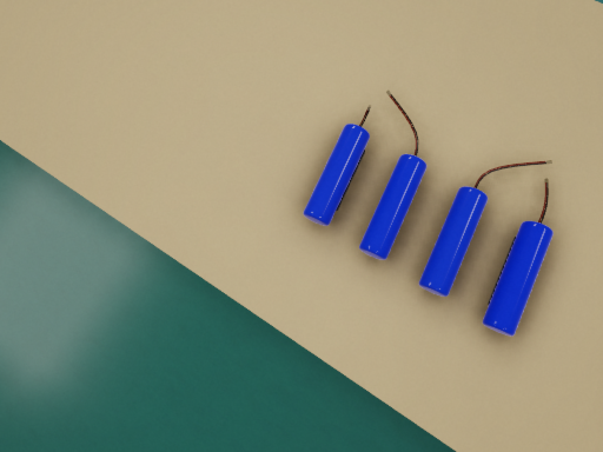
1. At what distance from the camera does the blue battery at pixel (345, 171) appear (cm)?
30.5 centimetres
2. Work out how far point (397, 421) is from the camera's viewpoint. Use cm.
30.4 centimetres
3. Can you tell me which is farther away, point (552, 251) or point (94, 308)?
point (94, 308)
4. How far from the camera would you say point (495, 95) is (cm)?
32.4 centimetres
